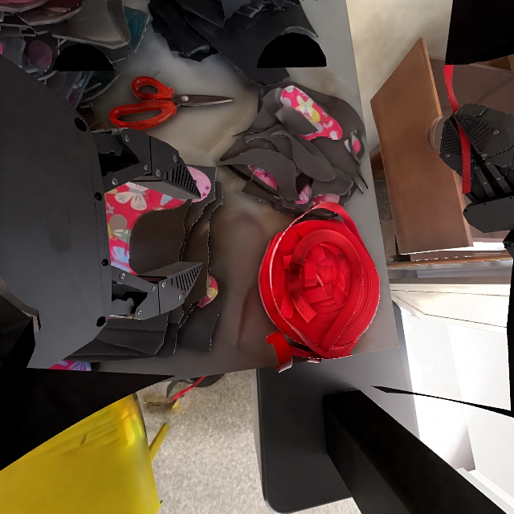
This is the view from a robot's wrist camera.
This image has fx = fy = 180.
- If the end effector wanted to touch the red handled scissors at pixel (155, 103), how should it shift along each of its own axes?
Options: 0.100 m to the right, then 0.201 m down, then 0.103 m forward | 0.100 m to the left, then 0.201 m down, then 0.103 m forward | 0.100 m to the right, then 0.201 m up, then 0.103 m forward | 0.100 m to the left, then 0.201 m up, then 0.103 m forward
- 0.100 m to the left, then 0.201 m up, then 0.103 m forward
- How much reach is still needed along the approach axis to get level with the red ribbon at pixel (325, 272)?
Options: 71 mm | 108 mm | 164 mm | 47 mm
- 108 mm
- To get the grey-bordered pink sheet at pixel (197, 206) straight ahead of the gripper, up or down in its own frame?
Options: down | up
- up
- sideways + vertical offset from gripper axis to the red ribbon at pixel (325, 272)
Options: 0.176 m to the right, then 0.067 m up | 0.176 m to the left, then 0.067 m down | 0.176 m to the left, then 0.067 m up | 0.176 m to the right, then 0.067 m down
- 0.176 m to the right, then 0.067 m down
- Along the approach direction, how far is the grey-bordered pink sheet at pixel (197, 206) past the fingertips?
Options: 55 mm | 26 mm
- 55 mm
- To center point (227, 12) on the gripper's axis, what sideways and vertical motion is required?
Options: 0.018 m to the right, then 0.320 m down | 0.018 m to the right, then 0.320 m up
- 0.018 m to the right, then 0.320 m up
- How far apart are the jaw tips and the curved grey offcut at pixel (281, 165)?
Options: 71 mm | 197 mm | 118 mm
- 197 mm
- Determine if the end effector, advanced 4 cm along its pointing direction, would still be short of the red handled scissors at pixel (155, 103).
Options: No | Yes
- Yes
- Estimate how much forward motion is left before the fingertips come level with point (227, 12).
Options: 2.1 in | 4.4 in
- 4.4 in
